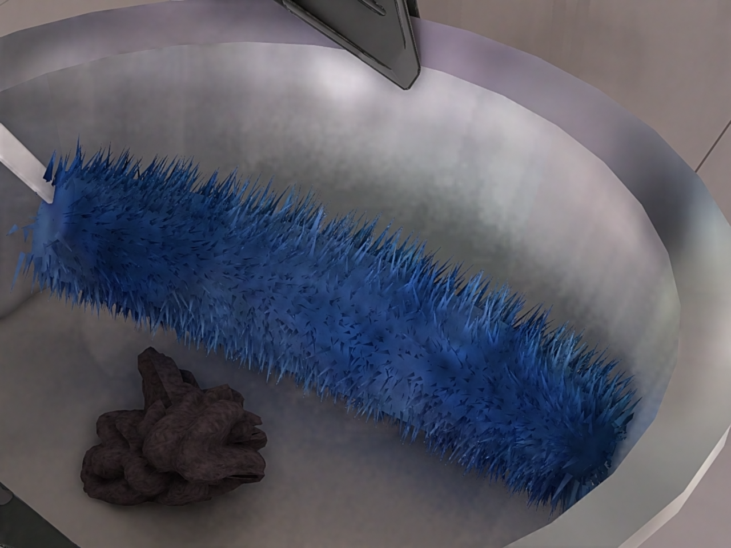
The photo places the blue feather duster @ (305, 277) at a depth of 0.606 m.
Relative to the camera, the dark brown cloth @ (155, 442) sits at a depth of 0.563 m.
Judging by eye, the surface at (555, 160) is 0.642 m from the camera.
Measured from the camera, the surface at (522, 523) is 0.592 m away.
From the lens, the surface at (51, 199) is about 0.614 m away.
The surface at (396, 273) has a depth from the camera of 0.617 m.
